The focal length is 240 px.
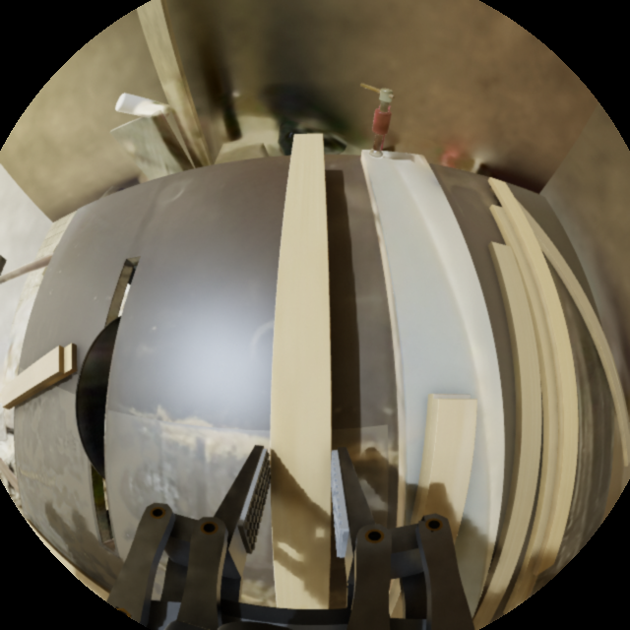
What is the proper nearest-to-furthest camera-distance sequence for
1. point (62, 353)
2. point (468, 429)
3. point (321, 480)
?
point (321, 480) < point (468, 429) < point (62, 353)

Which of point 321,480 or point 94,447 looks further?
point 94,447

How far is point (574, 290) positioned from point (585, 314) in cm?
3.9

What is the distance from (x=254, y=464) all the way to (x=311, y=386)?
0.170ft

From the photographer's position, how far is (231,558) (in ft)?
0.156

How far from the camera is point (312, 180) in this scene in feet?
0.628

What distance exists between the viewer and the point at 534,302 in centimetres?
19.7

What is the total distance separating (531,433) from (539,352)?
0.086 metres

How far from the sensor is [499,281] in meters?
0.214

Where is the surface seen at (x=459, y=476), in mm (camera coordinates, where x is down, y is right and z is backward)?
(110, 98, -120)

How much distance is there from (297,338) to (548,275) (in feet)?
1.016

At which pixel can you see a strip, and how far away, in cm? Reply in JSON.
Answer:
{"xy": [296, 406], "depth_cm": 12.6}

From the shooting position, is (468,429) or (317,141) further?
(317,141)

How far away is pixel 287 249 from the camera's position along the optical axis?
16.3 centimetres

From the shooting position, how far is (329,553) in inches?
3.60

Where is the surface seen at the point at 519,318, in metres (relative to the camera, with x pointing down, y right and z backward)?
(0.004, 0.210, -0.190)

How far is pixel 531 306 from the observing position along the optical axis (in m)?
0.198

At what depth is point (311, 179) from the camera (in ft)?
0.630

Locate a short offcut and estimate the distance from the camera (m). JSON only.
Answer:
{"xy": [47, 371], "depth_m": 0.162}
